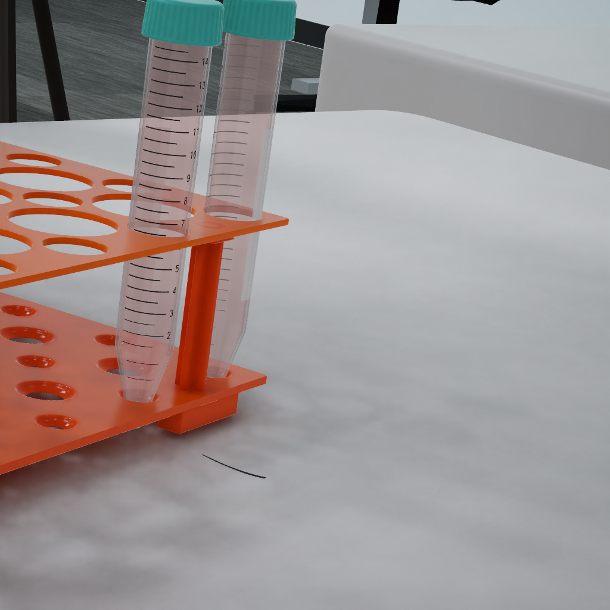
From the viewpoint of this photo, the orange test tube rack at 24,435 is 20.5 inches away.
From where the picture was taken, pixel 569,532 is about 21.1 inches away.
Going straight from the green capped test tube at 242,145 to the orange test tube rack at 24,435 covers 4.2 inches.
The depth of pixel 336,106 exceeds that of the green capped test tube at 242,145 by 52.6 inches.
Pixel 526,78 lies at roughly 69.0 inches from the camera.
